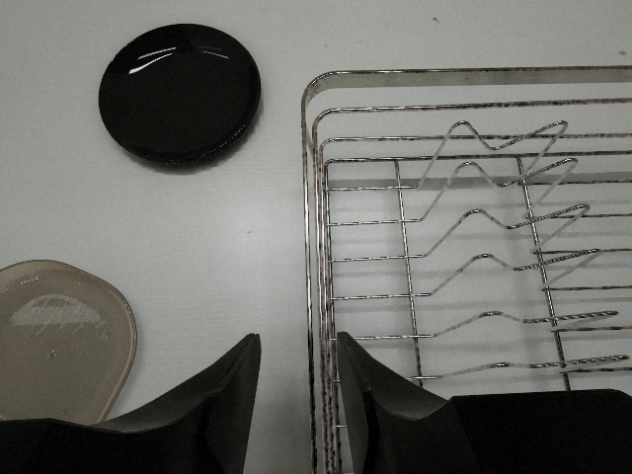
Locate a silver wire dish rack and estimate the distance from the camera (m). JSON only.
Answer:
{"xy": [336, 79], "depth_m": 0.183}

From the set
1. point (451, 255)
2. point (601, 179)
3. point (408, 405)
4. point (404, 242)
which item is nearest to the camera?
point (408, 405)

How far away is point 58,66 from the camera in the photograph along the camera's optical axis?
0.311 meters

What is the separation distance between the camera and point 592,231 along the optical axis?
282mm

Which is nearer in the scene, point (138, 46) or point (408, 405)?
point (408, 405)

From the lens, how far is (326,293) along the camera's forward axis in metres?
0.210

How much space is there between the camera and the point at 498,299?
0.266m

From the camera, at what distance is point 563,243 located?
0.278 meters

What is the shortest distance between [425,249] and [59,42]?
1.413 ft

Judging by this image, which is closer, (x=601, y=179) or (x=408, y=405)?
(x=408, y=405)

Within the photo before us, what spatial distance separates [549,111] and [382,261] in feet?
0.785

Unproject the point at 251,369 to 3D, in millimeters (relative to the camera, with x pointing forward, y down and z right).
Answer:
(121, 53, -26)

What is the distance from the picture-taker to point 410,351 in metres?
0.254

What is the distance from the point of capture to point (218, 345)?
252 mm

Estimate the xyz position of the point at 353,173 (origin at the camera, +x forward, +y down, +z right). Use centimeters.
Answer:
(29.0, -6.1, 3.6)

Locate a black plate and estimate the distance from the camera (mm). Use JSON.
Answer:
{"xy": [169, 85], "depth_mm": 305}

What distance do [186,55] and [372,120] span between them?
205mm

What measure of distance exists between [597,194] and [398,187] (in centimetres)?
20.6

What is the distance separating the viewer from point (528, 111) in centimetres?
31.0
